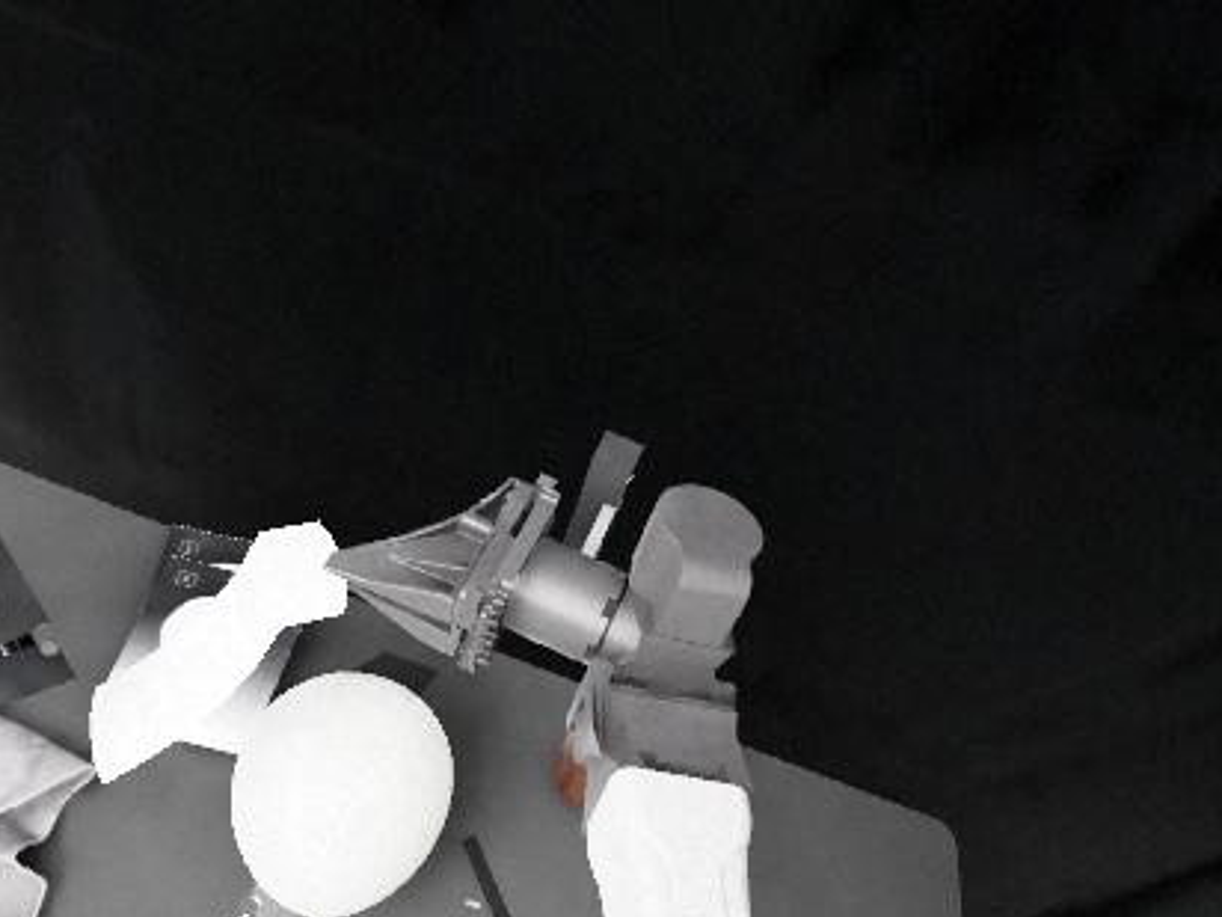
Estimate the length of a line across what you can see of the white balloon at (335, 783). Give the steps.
Actual span ≈ 15.9 cm
Opposite edges: (252, 727), (430, 848)
Span in pixels = √((430 − 252)² + (848 − 727)²) = 215 px
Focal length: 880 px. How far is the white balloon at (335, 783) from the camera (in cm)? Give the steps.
Distance = focal length × actual span ÷ span in pixels = 880 × 15.9 ÷ 215 = 65.1 cm
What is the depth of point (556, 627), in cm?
48.0
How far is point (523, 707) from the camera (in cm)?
86.0
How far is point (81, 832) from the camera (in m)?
0.686
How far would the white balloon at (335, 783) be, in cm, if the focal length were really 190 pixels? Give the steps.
Distance = focal length × actual span ÷ span in pixels = 190 × 15.9 ÷ 215 = 14.1 cm
